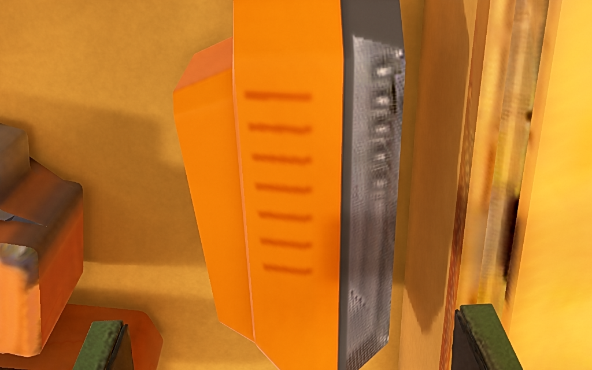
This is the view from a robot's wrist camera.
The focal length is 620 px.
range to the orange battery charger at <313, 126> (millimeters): 180
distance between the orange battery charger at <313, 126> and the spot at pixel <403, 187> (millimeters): 118
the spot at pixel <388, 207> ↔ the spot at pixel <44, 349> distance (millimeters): 168
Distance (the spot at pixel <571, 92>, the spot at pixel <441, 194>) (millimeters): 67
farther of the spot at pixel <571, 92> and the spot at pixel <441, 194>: spot at pixel <441, 194>
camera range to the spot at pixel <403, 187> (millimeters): 288
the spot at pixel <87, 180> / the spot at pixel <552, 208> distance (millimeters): 196
